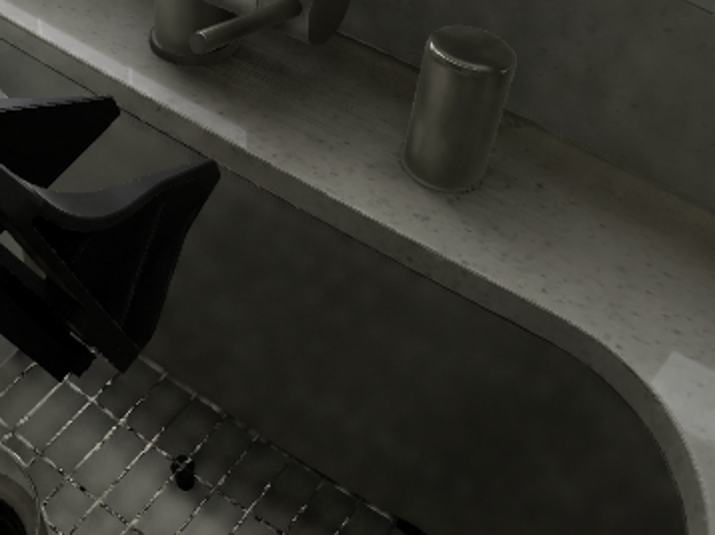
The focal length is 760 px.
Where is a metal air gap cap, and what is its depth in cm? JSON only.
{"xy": [467, 81], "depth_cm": 33.0}
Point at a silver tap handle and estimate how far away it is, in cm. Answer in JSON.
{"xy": [301, 1], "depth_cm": 34.7}
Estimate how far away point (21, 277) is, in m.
0.21
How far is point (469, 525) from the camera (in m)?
0.43
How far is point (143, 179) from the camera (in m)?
0.24
